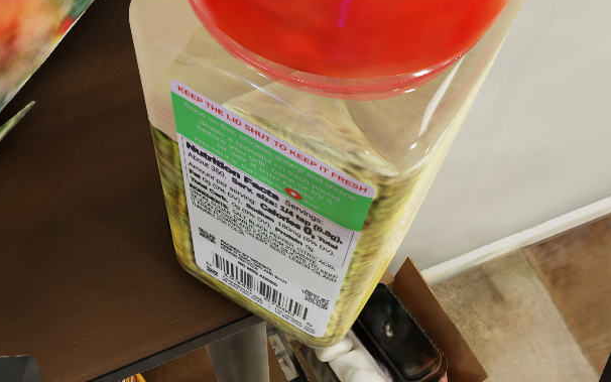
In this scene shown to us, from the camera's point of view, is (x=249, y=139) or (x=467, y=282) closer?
(x=249, y=139)

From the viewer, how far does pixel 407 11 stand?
3.90 inches

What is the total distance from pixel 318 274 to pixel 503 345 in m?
1.624

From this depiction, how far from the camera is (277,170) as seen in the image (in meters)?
0.137

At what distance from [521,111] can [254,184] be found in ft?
3.629

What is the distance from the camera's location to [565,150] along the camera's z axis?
1.411 meters

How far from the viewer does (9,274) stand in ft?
0.751

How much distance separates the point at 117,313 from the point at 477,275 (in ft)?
5.339

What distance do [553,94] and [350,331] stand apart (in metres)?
0.590

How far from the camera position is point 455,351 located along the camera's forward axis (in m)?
1.465

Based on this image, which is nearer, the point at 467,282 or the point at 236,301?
the point at 236,301

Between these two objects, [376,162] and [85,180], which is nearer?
[376,162]

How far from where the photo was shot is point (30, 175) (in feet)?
0.800

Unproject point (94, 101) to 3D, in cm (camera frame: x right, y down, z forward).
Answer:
(-7.1, -3.0, 25.7)

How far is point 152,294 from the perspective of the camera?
8.95 inches

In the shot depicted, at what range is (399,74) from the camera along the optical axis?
0.112 meters

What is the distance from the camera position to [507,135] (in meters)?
1.249

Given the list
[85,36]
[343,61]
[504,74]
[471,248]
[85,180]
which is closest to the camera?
[343,61]

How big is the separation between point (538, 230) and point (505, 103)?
67.8 cm

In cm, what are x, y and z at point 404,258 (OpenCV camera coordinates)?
(20.0, 13.7, 156.3)

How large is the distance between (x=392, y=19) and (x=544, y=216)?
5.523 feet

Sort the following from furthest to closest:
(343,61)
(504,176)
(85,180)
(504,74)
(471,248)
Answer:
(471,248)
(504,176)
(504,74)
(85,180)
(343,61)

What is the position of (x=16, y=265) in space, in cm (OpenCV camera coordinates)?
(-8.8, 2.3, 23.0)
